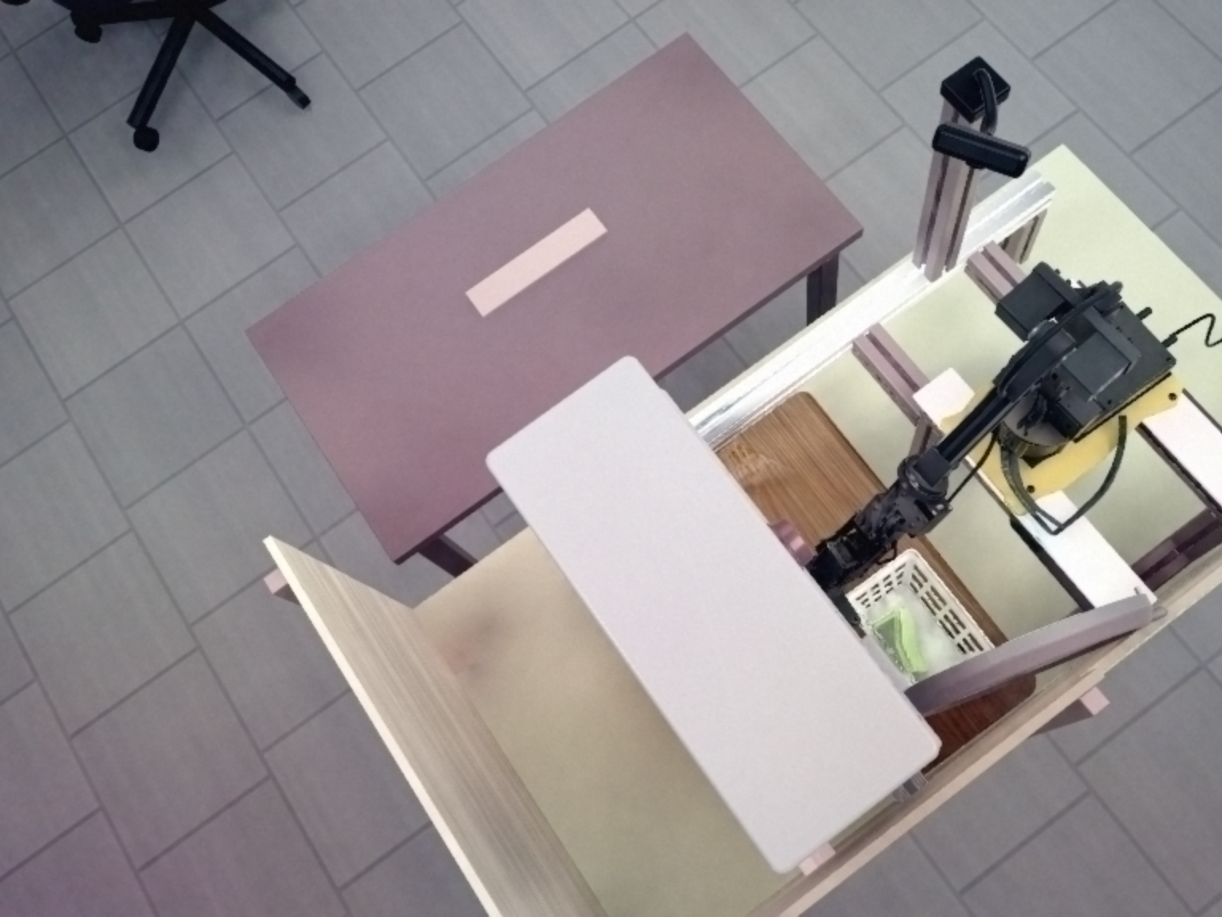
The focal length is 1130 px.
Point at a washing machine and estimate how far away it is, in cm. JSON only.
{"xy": [777, 769], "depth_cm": 78.0}
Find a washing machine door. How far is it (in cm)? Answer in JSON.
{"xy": [1068, 639], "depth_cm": 92.5}
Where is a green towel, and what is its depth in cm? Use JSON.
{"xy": [909, 640], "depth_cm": 122.4}
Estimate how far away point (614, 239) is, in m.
1.603
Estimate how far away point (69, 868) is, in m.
2.152
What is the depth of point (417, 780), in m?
0.996
